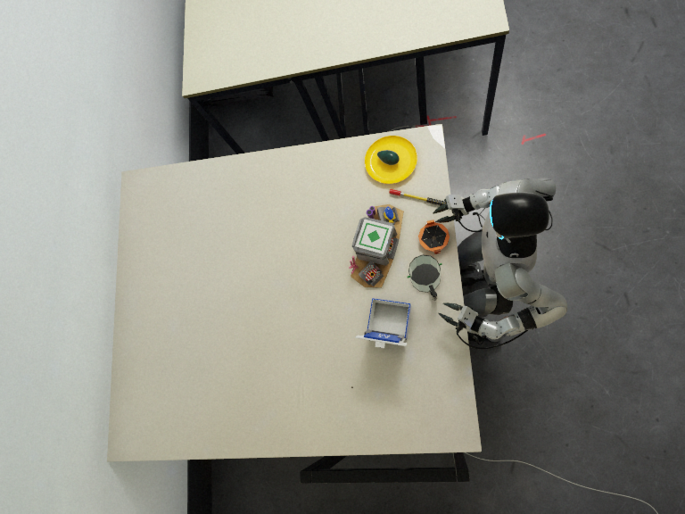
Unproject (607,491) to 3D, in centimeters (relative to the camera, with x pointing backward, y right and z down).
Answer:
(-202.4, 116.8, 103.0)

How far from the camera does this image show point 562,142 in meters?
2.481

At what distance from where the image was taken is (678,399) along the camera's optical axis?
2062 mm

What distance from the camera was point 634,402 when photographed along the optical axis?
209.2 cm

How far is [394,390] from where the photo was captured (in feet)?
5.105

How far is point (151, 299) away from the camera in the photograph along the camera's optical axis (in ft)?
6.025

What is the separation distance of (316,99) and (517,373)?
1958 millimetres

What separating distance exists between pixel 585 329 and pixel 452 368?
104.9 cm

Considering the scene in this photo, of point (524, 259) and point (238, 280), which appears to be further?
point (238, 280)

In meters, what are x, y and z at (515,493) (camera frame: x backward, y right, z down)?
(-2.094, 0.786, 1.074)

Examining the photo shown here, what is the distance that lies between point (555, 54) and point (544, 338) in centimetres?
161.3

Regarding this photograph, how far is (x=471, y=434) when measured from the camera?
1.473 m

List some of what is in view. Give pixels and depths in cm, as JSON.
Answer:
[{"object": "orange black polygonal ring", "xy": [443, 241], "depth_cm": 163.1}, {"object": "reef", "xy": [359, 264], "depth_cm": 169.3}, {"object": "cool box", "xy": [394, 315], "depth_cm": 161.7}, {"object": "tile", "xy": [375, 240], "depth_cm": 159.6}, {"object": "transparent cylindrical container", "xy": [420, 270], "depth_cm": 164.0}]

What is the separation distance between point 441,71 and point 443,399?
201.2 centimetres

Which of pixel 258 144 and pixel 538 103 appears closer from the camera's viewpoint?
pixel 538 103

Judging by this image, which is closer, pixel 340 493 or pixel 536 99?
pixel 340 493

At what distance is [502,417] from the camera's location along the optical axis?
7.175 feet

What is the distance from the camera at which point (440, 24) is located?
188.2cm
